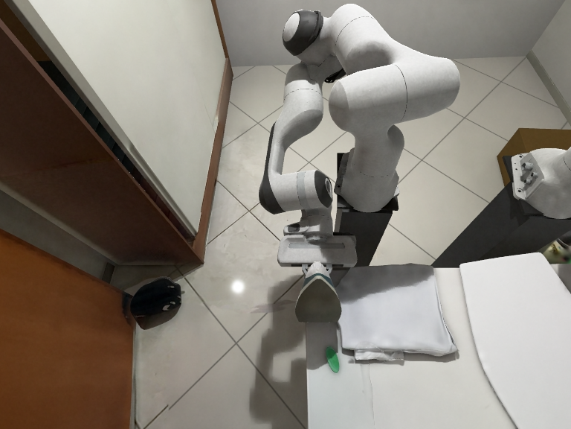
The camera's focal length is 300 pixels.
**Question:** How far apart are the folded white cloth at (392, 298) and the spot at pixel (408, 255) in real space, point to point? A rough figure will do.
**Answer:** 1.1 meters.

**Question:** I want to know how far the dark bag at (163, 304) is from the camera. A rough figure will do.
**Answer:** 1.6 meters.

**Question:** How far is the spot at pixel (168, 197) from where the picture was taken? A rough figure will do.
**Answer:** 1.4 meters.

**Question:** What depth would a depth sensor at the camera report for the wardrobe door at (130, 61)? A rough figure will do.
**Answer:** 1.1 meters.

**Question:** What's farther from the viewpoint: the spot at pixel (123, 389) or the folded white cloth at (392, 298)?
**Answer:** The spot at pixel (123, 389).

